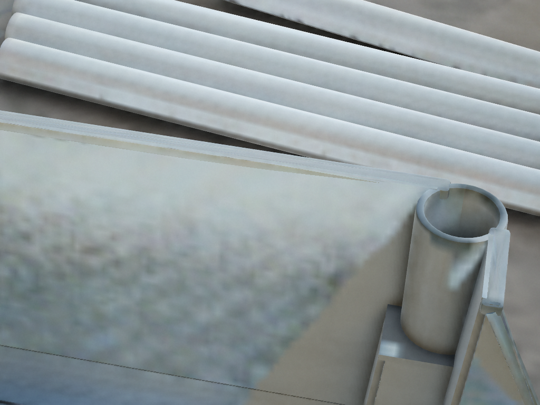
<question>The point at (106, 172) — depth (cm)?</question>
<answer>35.7cm.</answer>
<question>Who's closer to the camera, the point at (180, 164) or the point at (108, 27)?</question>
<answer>The point at (180, 164).</answer>
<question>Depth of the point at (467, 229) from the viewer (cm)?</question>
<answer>35.3cm.</answer>
